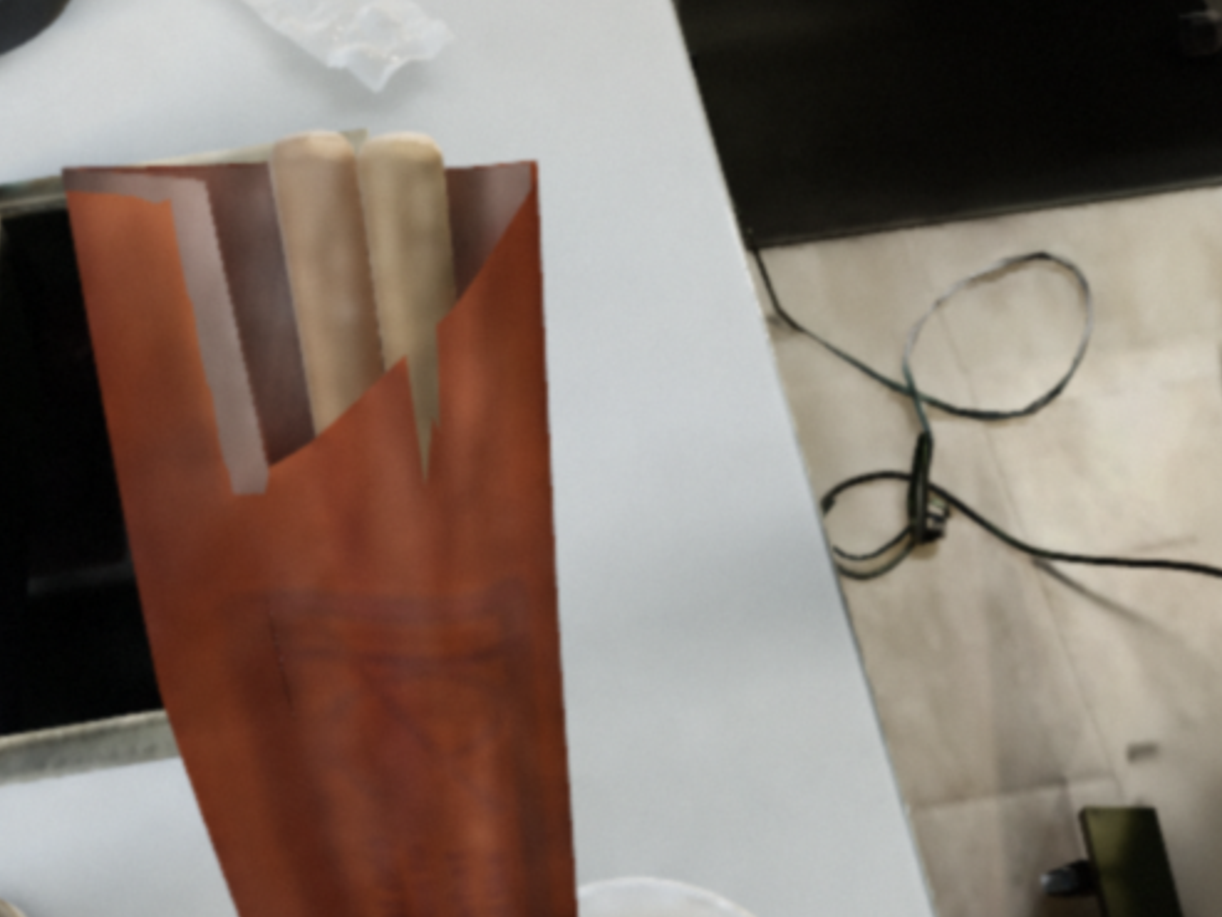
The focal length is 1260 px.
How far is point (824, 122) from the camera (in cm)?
174.2
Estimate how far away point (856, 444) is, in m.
1.501
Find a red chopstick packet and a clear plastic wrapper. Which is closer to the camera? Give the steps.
Red chopstick packet: at (422, 831), depth ≈ 10.3 cm
Clear plastic wrapper: at (330, 3), depth ≈ 60.2 cm
Depths: 10.3 < 60.2
Closer: red chopstick packet
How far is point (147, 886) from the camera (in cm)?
41.4
